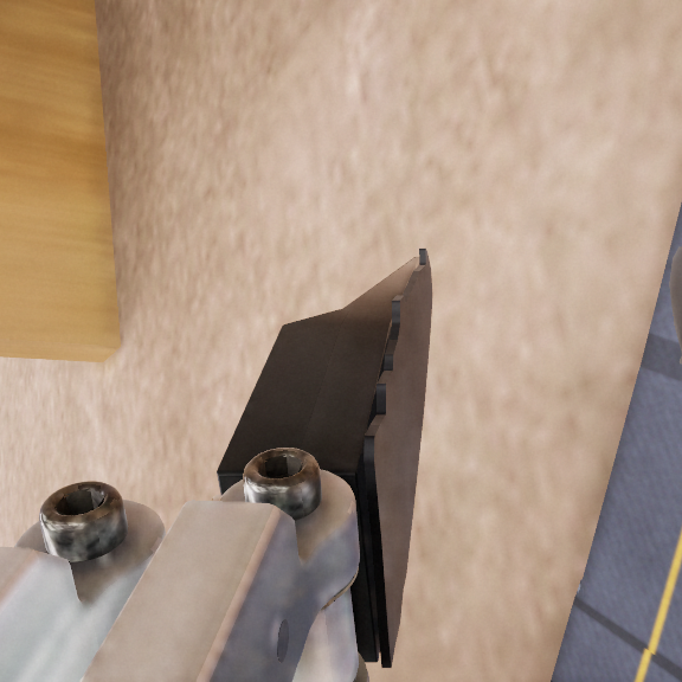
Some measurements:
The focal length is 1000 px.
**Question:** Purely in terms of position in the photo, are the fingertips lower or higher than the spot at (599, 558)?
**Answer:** In the photo, the fingertips appear higher than the spot at (599, 558).

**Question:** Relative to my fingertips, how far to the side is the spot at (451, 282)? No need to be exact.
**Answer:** Something like 2 cm left.

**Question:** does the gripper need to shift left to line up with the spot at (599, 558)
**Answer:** No

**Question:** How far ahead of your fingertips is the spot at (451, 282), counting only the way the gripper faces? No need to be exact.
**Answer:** Approximately 20 cm.

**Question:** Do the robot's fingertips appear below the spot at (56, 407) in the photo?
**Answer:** No.

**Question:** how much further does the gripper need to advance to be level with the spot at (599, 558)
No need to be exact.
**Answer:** Close to 10 cm.

